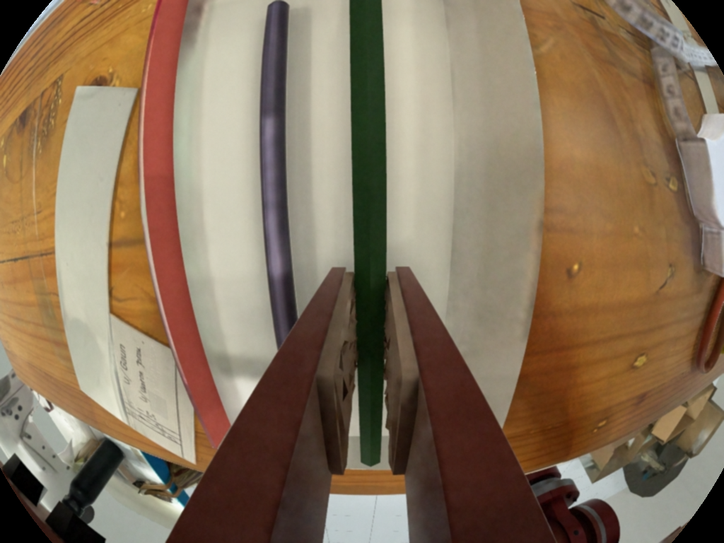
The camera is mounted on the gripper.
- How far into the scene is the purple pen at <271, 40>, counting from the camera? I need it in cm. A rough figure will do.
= 5
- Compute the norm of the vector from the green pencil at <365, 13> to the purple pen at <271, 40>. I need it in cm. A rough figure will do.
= 3
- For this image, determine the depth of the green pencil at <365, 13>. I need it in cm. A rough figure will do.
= 4
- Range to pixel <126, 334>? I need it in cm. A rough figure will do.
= 9
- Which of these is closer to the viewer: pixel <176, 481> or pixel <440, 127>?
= pixel <440, 127>
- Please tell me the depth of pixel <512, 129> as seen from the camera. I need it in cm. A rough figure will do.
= 6
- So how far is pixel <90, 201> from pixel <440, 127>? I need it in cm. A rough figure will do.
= 13
